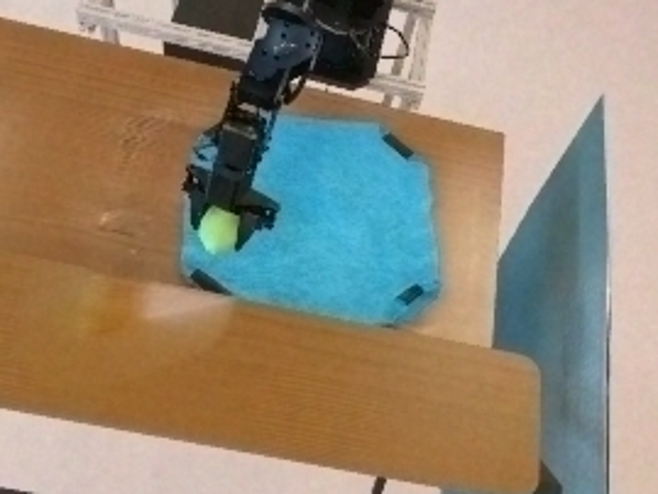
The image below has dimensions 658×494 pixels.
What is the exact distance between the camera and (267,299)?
815 millimetres

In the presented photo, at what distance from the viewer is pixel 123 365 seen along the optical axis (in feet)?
2.066

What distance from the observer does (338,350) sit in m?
0.661

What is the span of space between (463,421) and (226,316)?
227mm

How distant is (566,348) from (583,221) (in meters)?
0.164

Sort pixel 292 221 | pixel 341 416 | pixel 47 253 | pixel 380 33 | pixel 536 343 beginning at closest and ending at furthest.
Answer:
pixel 341 416 < pixel 47 253 < pixel 292 221 < pixel 536 343 < pixel 380 33

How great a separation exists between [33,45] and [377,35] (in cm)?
47.2

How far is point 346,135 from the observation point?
3.106ft

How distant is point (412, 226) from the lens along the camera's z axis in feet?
2.918

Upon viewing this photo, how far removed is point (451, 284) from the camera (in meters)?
0.857

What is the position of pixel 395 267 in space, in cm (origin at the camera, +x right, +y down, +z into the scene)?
(7.8, 2.4, 85.7)

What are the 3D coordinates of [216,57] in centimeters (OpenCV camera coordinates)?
(-19.3, -33.2, 133.2)

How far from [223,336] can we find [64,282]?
0.472 ft

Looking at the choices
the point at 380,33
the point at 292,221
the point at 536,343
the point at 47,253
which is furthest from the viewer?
the point at 380,33

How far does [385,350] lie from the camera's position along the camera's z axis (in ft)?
2.186

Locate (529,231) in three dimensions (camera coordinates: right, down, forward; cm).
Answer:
(31.8, -2.5, 115.9)

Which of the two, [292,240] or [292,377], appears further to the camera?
[292,240]

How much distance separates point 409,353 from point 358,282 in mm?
185

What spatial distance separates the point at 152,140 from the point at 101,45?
164mm

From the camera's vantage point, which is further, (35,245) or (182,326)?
(35,245)

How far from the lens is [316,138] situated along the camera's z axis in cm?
93.8

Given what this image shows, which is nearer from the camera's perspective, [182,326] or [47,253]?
[182,326]

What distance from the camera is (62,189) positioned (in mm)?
855
